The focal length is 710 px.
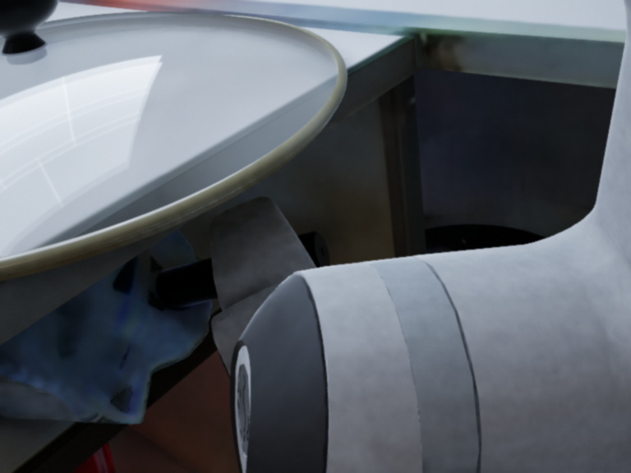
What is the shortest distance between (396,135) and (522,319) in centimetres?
26.0

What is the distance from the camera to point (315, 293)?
0.23 m

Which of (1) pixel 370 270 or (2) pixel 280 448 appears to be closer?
(2) pixel 280 448

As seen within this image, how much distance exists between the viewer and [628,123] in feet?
0.71

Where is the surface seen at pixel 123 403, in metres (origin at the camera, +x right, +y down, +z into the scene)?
(-0.134, 0.117, 0.497)

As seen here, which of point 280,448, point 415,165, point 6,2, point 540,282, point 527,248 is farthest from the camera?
point 415,165

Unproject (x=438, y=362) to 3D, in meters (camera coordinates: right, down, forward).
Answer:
(0.038, 0.039, 0.221)

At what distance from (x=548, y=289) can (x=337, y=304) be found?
2.84 inches

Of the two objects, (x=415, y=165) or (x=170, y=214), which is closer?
(x=170, y=214)

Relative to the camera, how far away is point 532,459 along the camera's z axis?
22.6cm

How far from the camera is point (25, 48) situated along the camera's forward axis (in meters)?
0.35

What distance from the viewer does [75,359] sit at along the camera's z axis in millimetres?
510

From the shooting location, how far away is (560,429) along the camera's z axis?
0.23 m

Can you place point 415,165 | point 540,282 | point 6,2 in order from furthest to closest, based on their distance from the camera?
point 415,165 → point 6,2 → point 540,282

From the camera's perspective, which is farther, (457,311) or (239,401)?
(239,401)

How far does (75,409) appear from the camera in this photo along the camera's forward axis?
48.2cm

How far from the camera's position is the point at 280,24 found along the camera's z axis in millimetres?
450

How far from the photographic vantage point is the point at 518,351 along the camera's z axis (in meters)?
0.23

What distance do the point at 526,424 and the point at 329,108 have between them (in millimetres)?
165

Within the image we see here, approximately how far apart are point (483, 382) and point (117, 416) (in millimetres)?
337

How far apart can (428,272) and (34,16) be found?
0.23 metres

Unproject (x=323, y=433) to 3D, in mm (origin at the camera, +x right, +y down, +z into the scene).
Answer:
(2, 59, 214)

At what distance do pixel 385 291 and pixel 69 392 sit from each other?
0.33m
